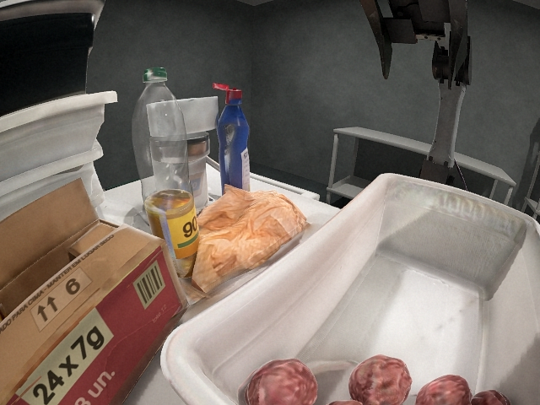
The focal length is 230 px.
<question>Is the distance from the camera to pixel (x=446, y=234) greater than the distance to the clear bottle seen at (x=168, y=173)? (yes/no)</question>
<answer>Yes.</answer>
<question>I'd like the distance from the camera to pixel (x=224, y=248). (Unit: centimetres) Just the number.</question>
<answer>34.2</answer>
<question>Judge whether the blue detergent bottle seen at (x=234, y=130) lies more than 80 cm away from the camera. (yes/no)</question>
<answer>No.</answer>
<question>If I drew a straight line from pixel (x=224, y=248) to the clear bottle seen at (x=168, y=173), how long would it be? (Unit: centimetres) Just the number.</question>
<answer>14.4</answer>
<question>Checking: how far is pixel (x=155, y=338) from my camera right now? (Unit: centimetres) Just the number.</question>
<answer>21.4</answer>
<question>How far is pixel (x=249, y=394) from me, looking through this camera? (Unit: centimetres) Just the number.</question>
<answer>14.3</answer>
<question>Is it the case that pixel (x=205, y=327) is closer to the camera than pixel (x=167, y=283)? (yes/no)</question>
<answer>Yes.</answer>
